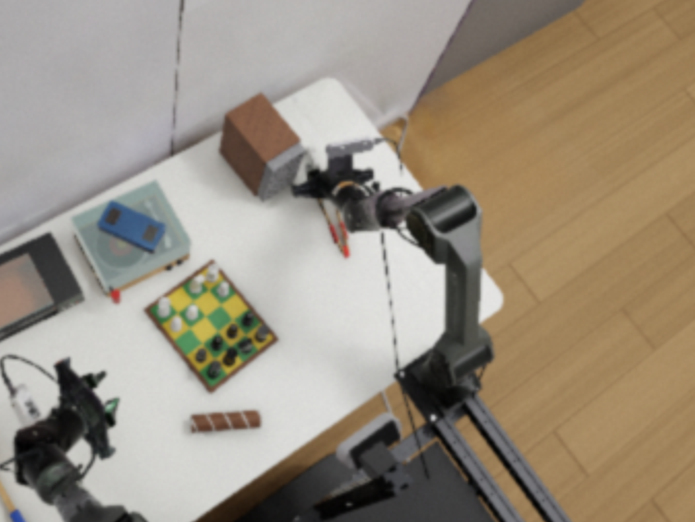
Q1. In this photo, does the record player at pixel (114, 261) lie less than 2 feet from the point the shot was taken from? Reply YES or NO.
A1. NO

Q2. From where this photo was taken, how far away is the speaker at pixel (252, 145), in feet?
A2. 5.0 feet from the camera.

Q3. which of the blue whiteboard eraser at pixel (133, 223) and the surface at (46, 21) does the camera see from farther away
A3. The more distant is the blue whiteboard eraser at pixel (133, 223).

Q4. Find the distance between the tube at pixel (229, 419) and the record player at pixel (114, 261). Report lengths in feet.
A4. roughly 1.1 feet

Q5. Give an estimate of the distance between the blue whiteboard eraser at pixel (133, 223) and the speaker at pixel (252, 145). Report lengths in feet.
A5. approx 0.8 feet

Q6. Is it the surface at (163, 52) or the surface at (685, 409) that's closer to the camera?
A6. It looks like the surface at (163, 52) is nearer.

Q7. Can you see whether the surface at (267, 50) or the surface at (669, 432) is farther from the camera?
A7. The surface at (669, 432) is further.

